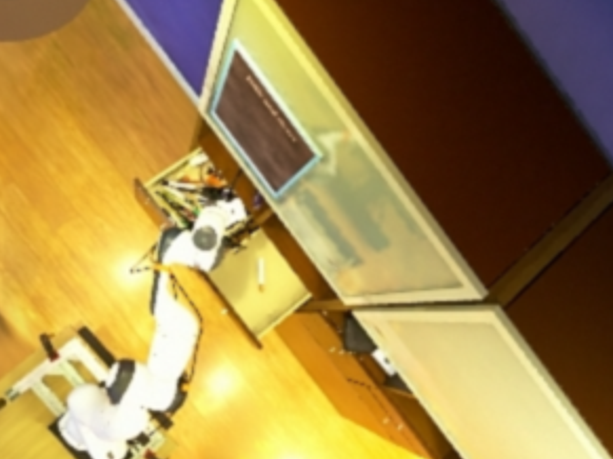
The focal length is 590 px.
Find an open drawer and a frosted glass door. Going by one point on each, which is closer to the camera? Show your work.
Open drawer: at (182, 163), depth: about 201.3 cm
Frosted glass door: at (344, 167), depth: about 113.2 cm
Compare the depths: 113.2 < 201.3
Closer: frosted glass door
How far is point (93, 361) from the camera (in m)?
2.111
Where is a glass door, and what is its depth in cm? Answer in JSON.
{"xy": [540, 445], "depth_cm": 122.9}
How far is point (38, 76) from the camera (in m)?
2.898
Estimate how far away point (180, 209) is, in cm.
205.2
